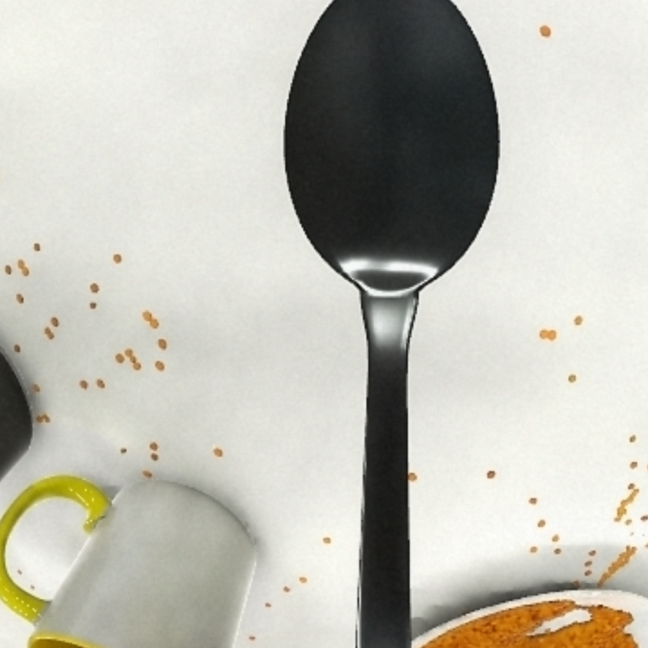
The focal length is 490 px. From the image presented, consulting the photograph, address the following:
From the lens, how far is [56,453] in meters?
0.230

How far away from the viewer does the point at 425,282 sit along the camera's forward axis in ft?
0.245

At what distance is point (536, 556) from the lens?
0.709 feet

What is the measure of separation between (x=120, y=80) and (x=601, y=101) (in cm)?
17.7

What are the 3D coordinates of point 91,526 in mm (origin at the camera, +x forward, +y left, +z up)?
(207, 115, -96)

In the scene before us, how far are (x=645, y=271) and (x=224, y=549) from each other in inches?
8.34

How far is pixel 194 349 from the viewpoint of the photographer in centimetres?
19.5

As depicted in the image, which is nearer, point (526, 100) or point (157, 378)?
point (526, 100)

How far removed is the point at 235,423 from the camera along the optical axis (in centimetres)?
20.6

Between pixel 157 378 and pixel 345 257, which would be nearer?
pixel 345 257

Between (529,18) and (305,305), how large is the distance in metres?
0.132

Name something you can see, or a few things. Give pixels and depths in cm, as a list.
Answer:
- bowl (645, 625): 21.4 cm
- spoon (417, 161): 7.0 cm
- white cup (130, 632): 14.3 cm

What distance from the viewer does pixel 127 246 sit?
18.3cm

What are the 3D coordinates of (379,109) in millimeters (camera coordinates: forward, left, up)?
(67, -8, 32)

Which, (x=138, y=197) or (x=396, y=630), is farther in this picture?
(x=138, y=197)

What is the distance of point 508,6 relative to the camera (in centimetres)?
13.4

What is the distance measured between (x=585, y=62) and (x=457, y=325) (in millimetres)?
109

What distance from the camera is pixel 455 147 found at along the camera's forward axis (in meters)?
0.067
